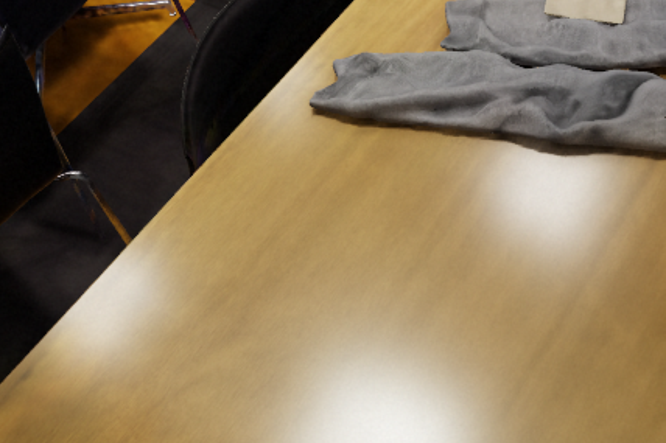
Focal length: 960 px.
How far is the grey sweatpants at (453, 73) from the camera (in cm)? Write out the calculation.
Physical size ≈ 39.6 cm
Endpoints: (336, 73), (653, 73)
Apparent size = 653 − 336 = 317 px
Distance from the camera = focal length × physical size ÷ apparent size = 960 × 39.6 ÷ 317 = 119.9 cm
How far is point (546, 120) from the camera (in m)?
1.156
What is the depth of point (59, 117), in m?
2.445
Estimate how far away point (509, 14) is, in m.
1.335
